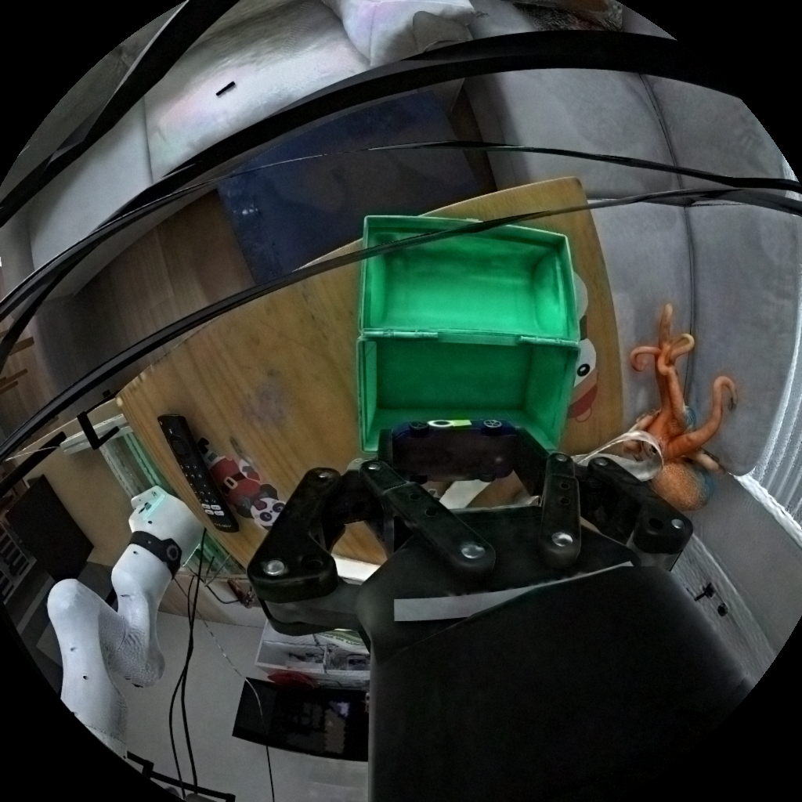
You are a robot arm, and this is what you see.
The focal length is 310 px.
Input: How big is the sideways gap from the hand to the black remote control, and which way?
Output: It's 230 millimetres to the left.
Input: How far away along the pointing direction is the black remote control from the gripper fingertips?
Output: About 78 millimetres, forward only.
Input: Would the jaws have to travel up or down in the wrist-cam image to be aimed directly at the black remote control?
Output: Move the hand down.
